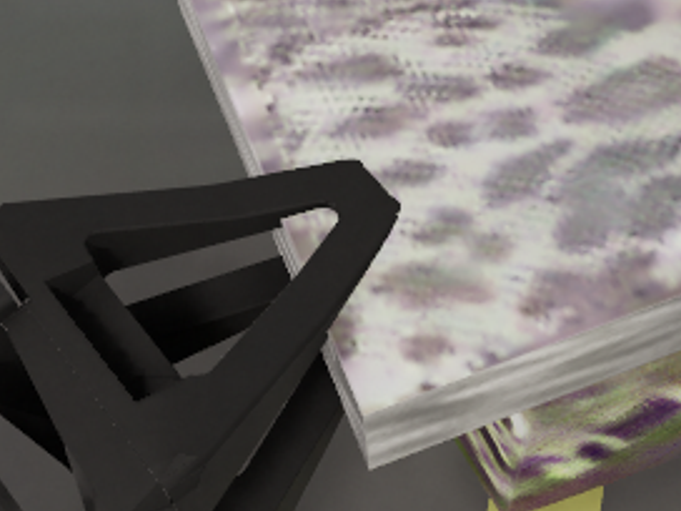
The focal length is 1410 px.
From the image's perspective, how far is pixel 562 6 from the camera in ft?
0.975

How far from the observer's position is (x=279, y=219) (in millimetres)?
276

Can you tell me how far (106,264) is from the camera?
0.890ft

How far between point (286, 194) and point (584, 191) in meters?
0.058

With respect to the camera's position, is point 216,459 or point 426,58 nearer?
point 216,459

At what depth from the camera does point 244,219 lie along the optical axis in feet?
0.894

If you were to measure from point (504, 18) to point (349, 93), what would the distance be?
0.037m

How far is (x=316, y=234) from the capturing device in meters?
0.274

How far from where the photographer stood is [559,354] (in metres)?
0.266

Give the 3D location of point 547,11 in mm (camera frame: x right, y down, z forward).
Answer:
(43, -51, 297)

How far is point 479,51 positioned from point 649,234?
5.4 centimetres

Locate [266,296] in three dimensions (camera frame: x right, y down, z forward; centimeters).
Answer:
(-1.6, 0.9, 29.8)

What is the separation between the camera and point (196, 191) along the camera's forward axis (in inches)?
10.77

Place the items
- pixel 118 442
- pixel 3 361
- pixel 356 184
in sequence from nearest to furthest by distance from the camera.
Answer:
pixel 118 442 < pixel 3 361 < pixel 356 184

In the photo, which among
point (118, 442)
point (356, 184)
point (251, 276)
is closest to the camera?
point (118, 442)

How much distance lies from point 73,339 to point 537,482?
12.3 centimetres

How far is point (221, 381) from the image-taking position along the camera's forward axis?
245 mm

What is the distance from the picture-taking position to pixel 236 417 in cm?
24.2

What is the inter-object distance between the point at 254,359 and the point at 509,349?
0.047 meters

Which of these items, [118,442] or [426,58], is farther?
[426,58]

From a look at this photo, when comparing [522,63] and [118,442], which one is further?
[522,63]

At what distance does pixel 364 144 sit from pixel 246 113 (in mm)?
25

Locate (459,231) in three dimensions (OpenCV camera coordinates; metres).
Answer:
(0.023, -0.005, 0.273)
